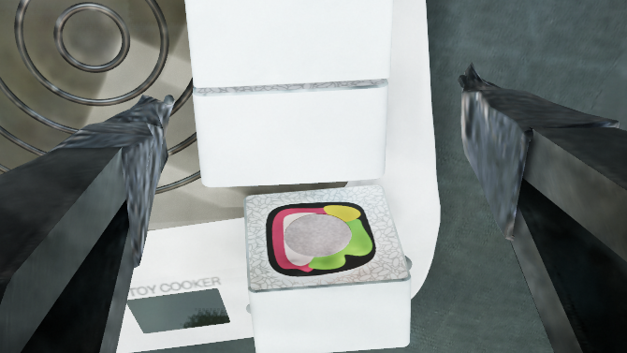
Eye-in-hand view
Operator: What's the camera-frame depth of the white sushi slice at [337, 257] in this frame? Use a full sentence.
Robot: From the viewpoint of this photo, the white sushi slice at [337, 257] is 175 millimeters away.
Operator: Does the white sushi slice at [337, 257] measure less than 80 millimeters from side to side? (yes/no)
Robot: Yes.
